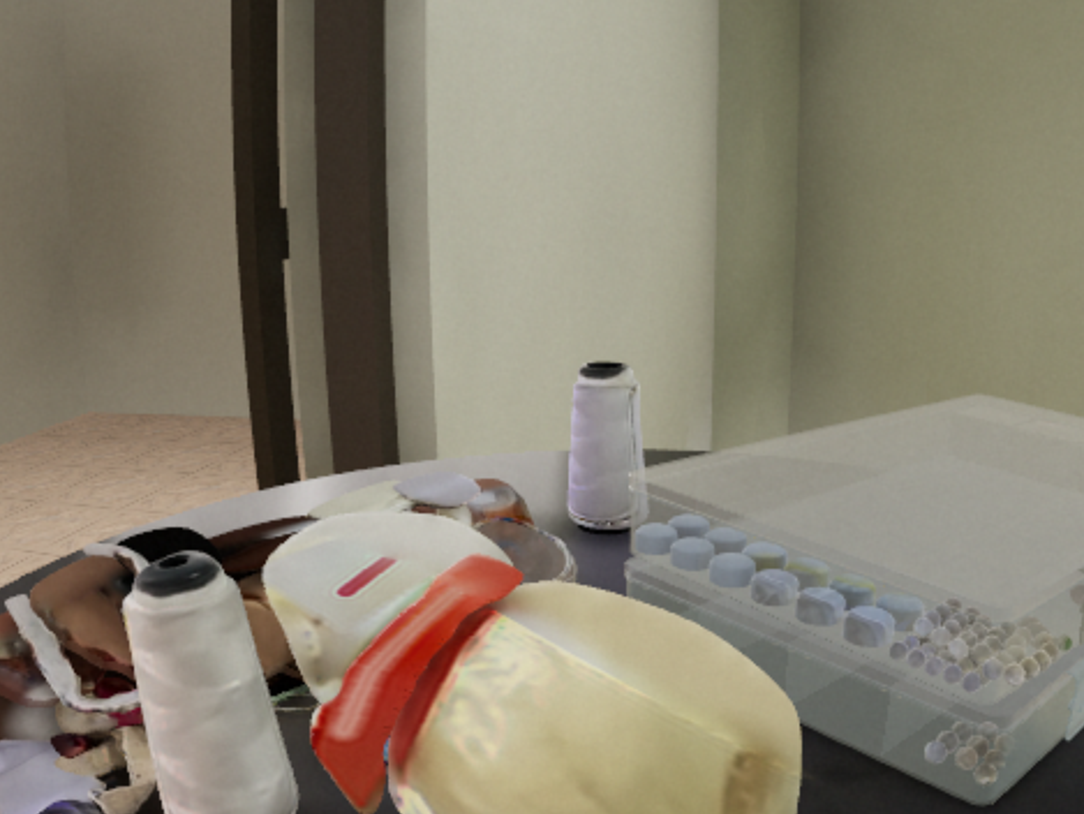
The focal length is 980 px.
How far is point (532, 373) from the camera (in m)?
1.543
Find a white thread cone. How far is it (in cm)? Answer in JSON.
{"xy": [611, 412], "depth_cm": 62.3}
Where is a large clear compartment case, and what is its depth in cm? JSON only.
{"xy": [911, 736], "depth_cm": 38.1}
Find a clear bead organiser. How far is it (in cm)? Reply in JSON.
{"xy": [1013, 574], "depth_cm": 36.6}
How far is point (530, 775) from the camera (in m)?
0.129
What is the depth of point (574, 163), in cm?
162.7
